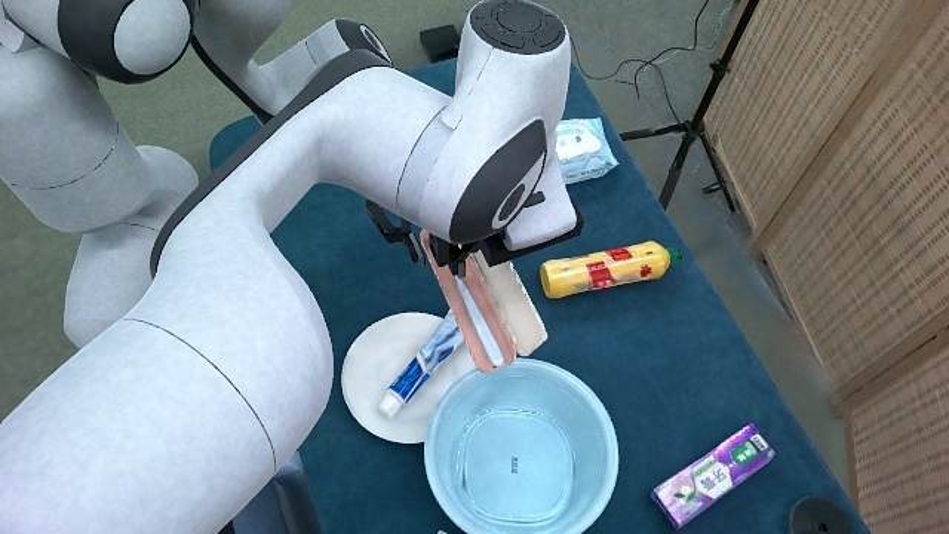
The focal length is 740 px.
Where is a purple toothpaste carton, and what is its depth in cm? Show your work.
Position in the image: (722, 466)
Opposite edges: (662, 511), (762, 437)
Size in pixels = √((762 − 662)² + (511 − 437)²) = 124 px
Physical size ≈ 18.5 cm
Distance from the camera = focal length × physical size / size in pixels = 740 × 18.5 / 124 = 110.4 cm
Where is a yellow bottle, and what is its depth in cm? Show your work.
Position in the image: (590, 278)
Opposite edges: (541, 281), (670, 257)
Size in pixels = √((670 − 541)² + (281 − 257)²) = 131 px
Physical size ≈ 21.0 cm
Distance from the camera = focal length × physical size / size in pixels = 740 × 21.0 / 131 = 118.6 cm
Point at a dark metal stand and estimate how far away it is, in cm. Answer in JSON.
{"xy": [722, 63], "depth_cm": 177.9}
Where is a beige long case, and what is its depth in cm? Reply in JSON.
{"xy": [525, 328], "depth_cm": 83.3}
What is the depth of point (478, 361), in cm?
84.8
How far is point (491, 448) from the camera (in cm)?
107.7
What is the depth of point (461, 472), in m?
1.060
